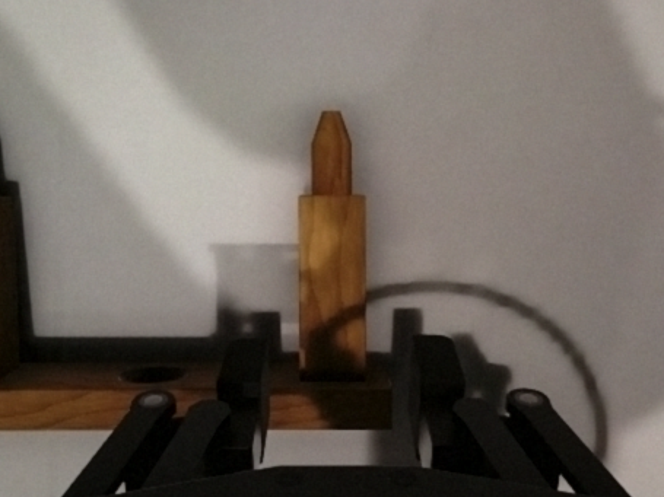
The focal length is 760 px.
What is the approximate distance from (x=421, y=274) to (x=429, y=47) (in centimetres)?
5.8

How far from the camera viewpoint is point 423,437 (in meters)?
0.135

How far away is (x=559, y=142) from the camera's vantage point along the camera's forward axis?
0.194m

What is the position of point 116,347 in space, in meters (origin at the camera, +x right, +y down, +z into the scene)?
(-0.058, 0.027, 0.204)

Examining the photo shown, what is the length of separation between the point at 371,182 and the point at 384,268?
0.023m

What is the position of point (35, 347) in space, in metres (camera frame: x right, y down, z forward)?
(-0.080, 0.027, 0.204)

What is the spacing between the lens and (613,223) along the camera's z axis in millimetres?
198

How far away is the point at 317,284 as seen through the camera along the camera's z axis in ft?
0.595

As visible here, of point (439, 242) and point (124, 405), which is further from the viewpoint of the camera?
point (439, 242)

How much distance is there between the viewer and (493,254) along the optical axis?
200 mm

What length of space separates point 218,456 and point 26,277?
3.99 inches

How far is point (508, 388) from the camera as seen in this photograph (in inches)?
8.16

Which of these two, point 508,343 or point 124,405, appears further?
point 508,343

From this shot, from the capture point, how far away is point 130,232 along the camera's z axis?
0.198 meters

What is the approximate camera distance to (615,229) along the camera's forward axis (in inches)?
7.82

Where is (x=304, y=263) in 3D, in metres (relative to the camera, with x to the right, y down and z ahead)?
(-0.007, 0.003, 0.181)

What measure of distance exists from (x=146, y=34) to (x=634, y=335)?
14.9cm

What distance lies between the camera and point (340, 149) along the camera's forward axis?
0.182 meters

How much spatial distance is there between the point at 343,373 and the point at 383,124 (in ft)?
0.208

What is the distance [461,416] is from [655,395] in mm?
105
